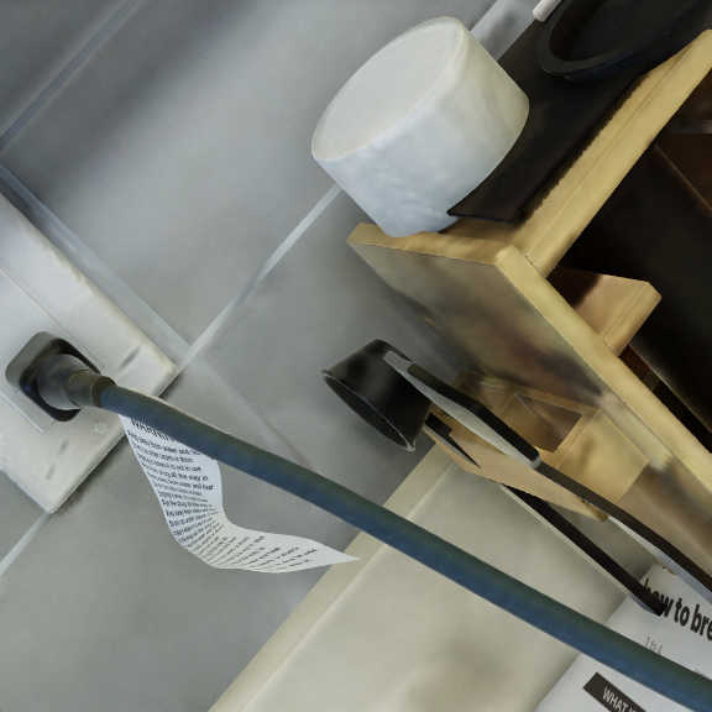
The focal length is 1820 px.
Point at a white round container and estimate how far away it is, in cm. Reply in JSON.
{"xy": [391, 124], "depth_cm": 58.7}
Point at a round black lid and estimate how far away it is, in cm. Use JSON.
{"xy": [659, 51], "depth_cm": 56.9}
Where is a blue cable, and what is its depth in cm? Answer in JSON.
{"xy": [462, 563], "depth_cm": 48.0}
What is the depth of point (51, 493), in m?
0.656
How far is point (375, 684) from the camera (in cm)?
69.0
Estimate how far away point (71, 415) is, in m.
0.625
